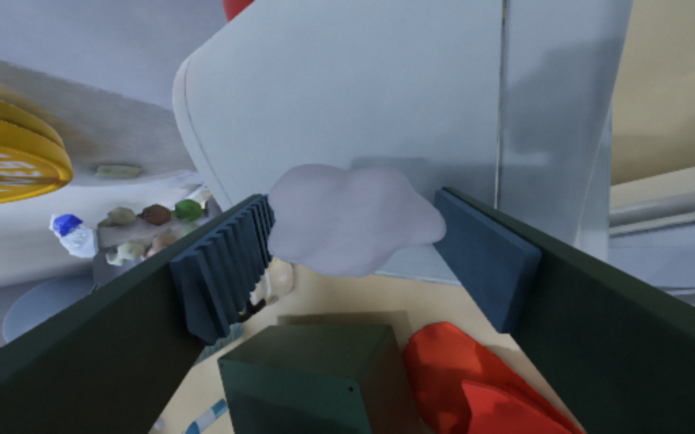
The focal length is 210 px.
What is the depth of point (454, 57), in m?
0.074
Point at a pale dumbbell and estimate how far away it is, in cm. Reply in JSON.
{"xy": [117, 217], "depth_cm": 61.0}
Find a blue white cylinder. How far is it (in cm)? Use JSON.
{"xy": [197, 425], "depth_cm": 101.3}
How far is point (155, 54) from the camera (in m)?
0.351
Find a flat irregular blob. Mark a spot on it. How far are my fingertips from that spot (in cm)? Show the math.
Where the fingertips would meet: at (352, 219), depth: about 8.7 cm
Flat irregular blob: at (334, 206), depth: about 6.8 cm
Ahead = object depth - fingertip depth = 6.8 - 8.7 = -1.9 cm
Right of the fingertips: about -0.6 cm
Down from the fingertips: about -0.4 cm
Straight-line distance = sqrt(ahead^2 + right^2 + down^2) = sqrt((-1.9)^2 + (-0.6)^2 + (-0.4)^2) = 2.0 cm
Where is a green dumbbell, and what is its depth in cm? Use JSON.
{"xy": [186, 210], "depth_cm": 74.7}
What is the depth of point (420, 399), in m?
0.558
